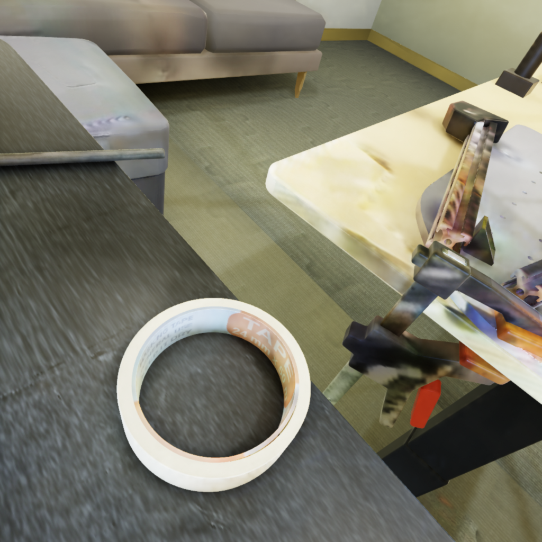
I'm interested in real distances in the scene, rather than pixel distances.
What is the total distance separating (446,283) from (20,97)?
0.408 m

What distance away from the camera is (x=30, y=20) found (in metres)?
1.222

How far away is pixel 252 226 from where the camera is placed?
1406mm

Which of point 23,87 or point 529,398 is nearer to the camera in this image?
point 23,87

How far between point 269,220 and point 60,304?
1267mm

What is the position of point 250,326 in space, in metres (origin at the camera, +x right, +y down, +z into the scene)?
(-0.012, 0.032, 0.211)

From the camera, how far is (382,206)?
1.116 ft

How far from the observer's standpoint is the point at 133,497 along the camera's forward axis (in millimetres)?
158

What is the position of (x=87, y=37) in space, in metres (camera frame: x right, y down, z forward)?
(-0.686, -0.874, 1.359)

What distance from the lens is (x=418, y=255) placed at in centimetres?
24.8

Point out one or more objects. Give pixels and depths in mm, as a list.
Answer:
- beige tape roll [234, 470]: 151 mm
- dark block [460, 112]: 466 mm
- thin rod [122, 156]: 307 mm

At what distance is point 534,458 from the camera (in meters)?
1.020

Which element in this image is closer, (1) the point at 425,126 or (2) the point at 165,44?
(1) the point at 425,126

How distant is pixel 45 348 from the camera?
0.192 m

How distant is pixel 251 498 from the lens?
0.550 ft

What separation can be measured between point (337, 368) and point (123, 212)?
917 mm

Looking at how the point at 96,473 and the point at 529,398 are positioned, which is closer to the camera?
the point at 96,473

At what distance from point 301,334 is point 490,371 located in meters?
0.862
